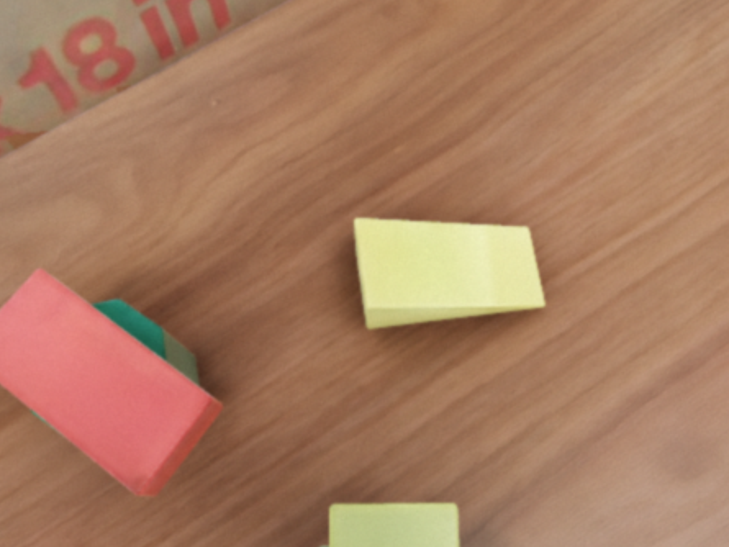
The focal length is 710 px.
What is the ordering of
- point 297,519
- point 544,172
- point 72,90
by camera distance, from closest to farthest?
point 297,519, point 544,172, point 72,90

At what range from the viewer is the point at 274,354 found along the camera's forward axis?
233 mm

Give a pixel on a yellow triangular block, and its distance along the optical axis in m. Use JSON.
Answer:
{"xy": [403, 287], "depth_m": 0.217}

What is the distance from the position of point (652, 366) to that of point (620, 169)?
0.232ft

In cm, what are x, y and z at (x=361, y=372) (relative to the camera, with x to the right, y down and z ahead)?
(-0.1, 3.2, 23.1)

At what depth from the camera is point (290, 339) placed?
23.5cm

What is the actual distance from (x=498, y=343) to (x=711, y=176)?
99 mm

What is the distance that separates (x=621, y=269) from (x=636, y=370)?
35 millimetres

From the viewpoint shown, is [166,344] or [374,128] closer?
[166,344]

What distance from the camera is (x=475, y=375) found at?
0.23 metres

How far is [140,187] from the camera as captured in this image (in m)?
0.25

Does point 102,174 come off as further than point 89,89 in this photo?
No

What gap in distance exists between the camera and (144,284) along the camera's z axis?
24.1 centimetres

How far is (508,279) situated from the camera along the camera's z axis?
0.23 metres

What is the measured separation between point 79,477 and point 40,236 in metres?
0.09

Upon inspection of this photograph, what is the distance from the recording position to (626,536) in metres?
0.21

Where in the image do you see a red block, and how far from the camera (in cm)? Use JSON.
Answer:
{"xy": [148, 405], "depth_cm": 17.4}

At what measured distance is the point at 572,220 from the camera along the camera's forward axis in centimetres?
24.8

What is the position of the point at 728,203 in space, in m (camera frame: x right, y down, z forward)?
(0.127, -0.024, 0.250)
